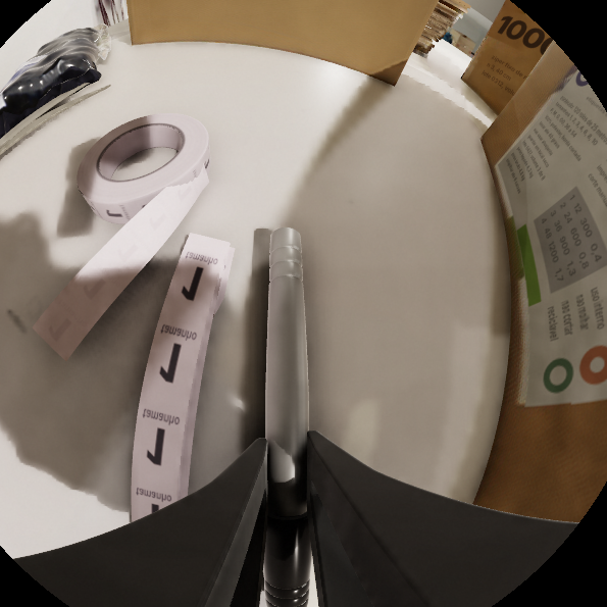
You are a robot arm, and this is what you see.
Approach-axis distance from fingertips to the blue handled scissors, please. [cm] 6.6 cm more.
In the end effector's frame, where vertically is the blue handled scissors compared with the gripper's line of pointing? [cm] 19.0 cm up relative to the gripper axis.
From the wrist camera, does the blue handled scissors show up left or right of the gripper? That's left.
